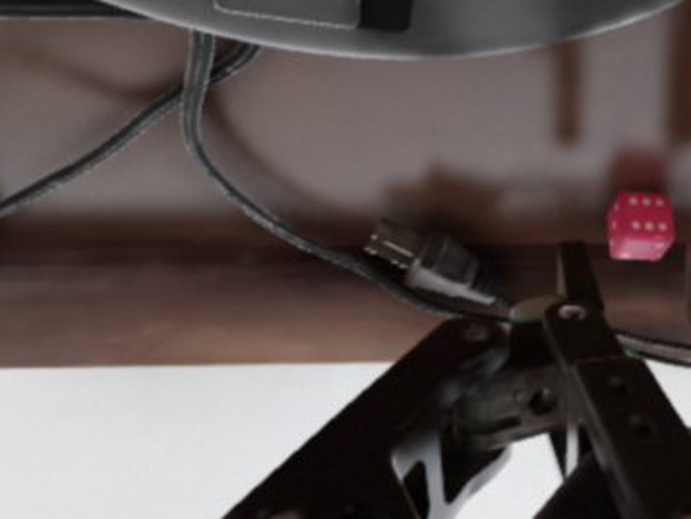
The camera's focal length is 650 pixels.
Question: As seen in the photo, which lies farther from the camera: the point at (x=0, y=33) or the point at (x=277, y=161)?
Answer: the point at (x=277, y=161)

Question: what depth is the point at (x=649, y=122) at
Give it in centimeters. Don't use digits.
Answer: thirteen centimetres

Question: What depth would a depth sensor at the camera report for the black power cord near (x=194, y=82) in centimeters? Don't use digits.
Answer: thirteen centimetres

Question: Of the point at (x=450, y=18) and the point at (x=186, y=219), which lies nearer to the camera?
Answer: the point at (x=450, y=18)

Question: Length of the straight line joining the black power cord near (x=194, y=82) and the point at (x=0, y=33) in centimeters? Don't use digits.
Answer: four centimetres

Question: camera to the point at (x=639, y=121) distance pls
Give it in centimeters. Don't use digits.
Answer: thirteen centimetres

